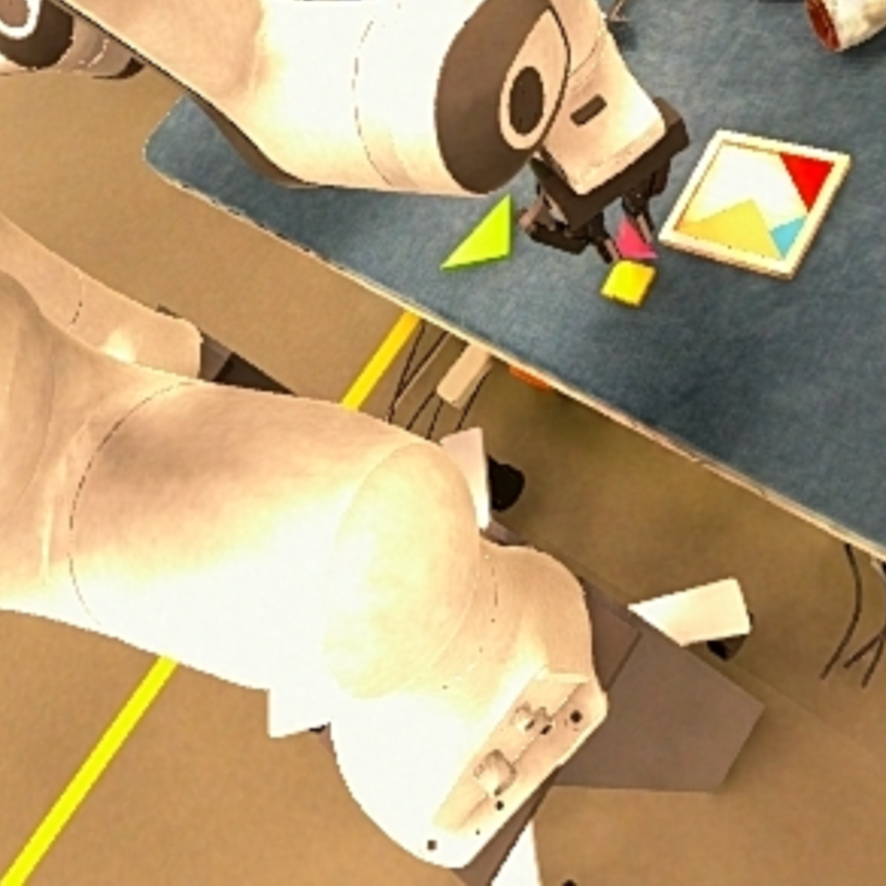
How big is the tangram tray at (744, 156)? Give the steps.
Real size ≈ 11.8 cm
Edges: (688, 180), (821, 218)
Size in the image = √((821 - 688)² + (218 - 180)²) = 138 px
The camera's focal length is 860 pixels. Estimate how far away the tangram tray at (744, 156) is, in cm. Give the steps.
Distance from the camera = focal length × real size / size in the image = 860 × 11.8 / 138 = 73.5 cm
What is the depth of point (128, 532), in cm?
29.4
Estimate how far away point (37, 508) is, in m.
0.305
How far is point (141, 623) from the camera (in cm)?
30.2
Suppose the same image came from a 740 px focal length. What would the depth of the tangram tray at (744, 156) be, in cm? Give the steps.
Distance from the camera = focal length × real size / size in the image = 740 × 11.8 / 138 = 63.3 cm
